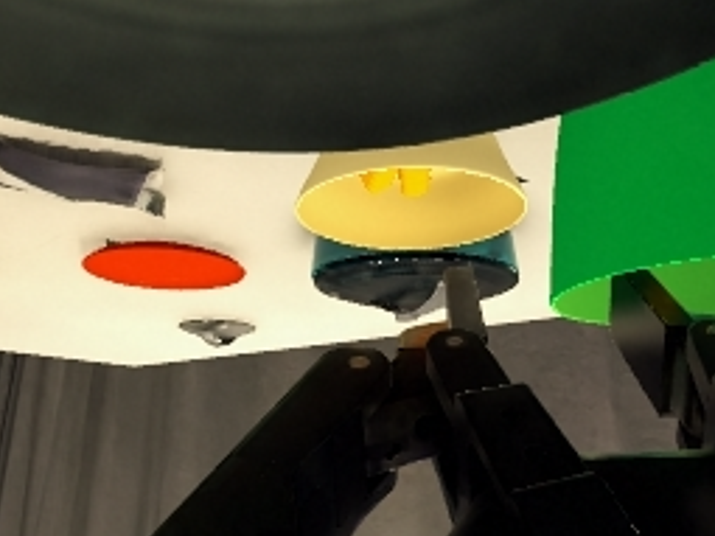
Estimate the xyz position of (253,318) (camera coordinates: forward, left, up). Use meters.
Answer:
(0.601, 0.095, -0.044)

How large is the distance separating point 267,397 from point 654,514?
1359 mm

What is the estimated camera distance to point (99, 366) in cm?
187.4

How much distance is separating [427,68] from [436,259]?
0.144 metres

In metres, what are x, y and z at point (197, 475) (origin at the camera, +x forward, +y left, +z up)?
(1.459, 0.347, -0.446)

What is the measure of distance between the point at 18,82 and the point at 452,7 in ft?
0.360

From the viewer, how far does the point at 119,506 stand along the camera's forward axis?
5.258 feet

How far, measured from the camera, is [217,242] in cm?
37.9

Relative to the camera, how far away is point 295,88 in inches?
6.69

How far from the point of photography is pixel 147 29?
0.159 m

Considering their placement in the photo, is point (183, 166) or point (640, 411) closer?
point (183, 166)

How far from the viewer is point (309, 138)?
0.174 m

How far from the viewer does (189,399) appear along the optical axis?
4.985 ft

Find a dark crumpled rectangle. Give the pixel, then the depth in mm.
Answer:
(74, 183), 280 mm

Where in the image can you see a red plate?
(152, 259)

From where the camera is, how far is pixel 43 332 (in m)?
0.678

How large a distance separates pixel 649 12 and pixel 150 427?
1631 millimetres

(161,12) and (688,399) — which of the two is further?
(161,12)

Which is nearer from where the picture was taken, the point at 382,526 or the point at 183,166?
the point at 183,166
